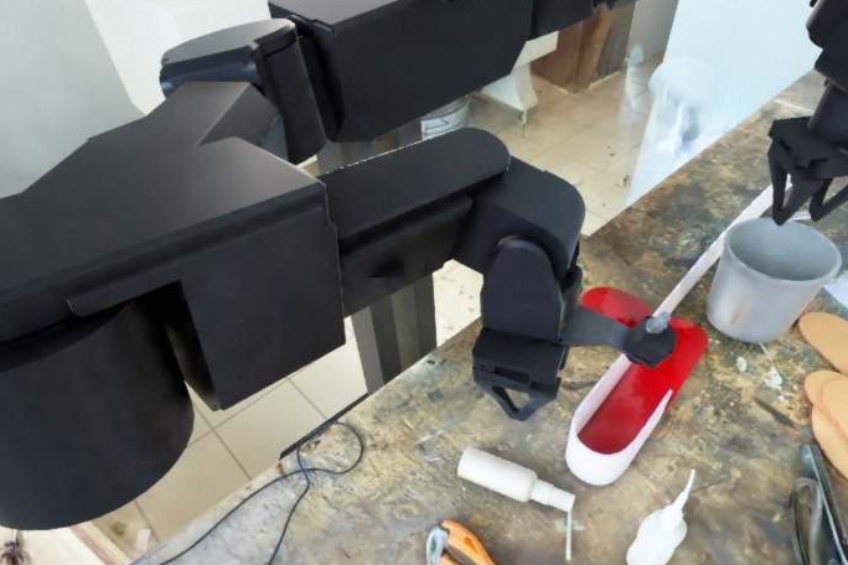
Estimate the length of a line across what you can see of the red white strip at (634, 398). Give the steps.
Physical span ≈ 7.2 cm
Opposite edges: (602, 377), (660, 416)
Span in pixels = √((660 - 602)² + (416 - 377)²) = 70 px
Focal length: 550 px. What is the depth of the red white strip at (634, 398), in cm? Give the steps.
Depth = focal length × physical span / span in pixels = 550 × 7.2 / 70 = 56.6 cm
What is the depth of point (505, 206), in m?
0.34
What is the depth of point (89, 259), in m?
0.19
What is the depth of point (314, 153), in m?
0.51
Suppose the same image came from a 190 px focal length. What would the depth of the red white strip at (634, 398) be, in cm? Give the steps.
Depth = focal length × physical span / span in pixels = 190 × 7.2 / 70 = 19.5 cm
